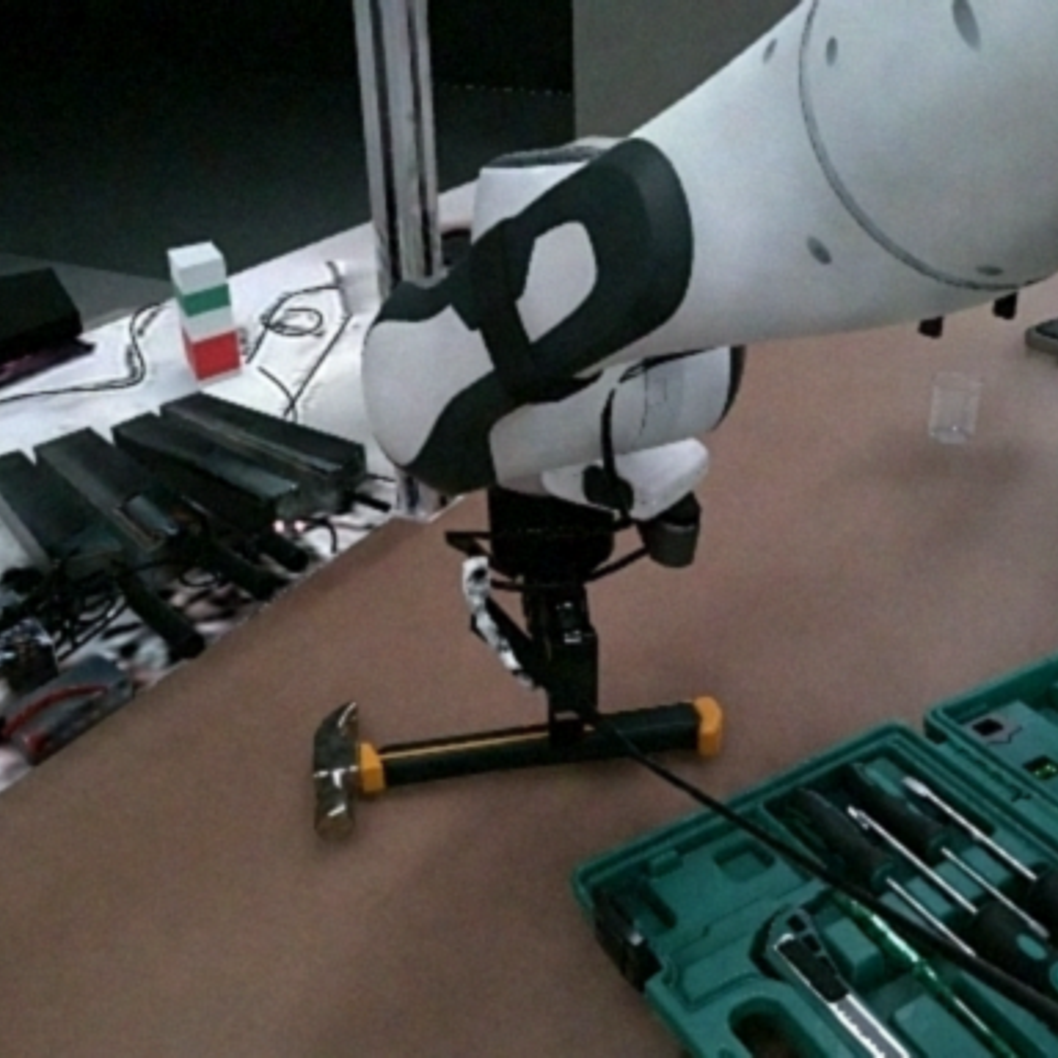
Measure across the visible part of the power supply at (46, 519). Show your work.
Actual span ~ 5.8 cm
Edge pixels: (22, 545), (69, 496)
Span in pixels = sqrt((69 - 22)**2 + (545 - 496)**2) = 68 px
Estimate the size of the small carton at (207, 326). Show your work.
Actual span ~ 15.5 cm
Edge pixels: (193, 245), (218, 382)
Span in pixels = sqrt((218 - 193)**2 + (382 - 245)**2) = 139 px
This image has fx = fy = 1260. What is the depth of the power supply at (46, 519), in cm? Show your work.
Distance from the camera = focal length * actual span / span in pixels = 1260 * 5.8 / 68 = 107.5 cm
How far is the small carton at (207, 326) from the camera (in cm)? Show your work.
Distance from the camera = focal length * actual span / span in pixels = 1260 * 15.5 / 139 = 140.5 cm
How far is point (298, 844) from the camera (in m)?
0.771
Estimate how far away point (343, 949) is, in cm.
69.8
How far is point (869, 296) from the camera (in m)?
0.377
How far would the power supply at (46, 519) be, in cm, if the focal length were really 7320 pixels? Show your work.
Distance from the camera = focal length * actual span / span in pixels = 7320 * 5.8 / 68 = 624.4 cm
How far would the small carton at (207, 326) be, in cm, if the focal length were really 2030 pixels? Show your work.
Distance from the camera = focal length * actual span / span in pixels = 2030 * 15.5 / 139 = 226.4 cm
